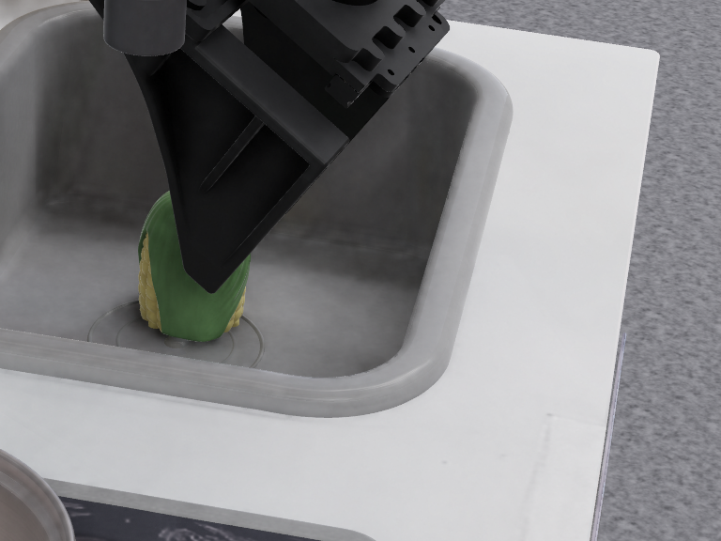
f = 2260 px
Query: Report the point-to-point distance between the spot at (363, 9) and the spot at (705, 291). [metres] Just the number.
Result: 1.356
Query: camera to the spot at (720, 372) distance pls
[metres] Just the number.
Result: 1.878
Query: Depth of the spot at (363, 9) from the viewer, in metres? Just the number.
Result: 0.678
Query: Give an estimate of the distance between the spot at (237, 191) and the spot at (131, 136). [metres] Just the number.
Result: 0.140
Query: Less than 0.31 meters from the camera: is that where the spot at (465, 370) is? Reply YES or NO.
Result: NO
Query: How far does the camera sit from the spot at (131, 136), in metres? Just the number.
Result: 0.822
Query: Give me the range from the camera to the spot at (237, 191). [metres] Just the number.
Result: 0.692
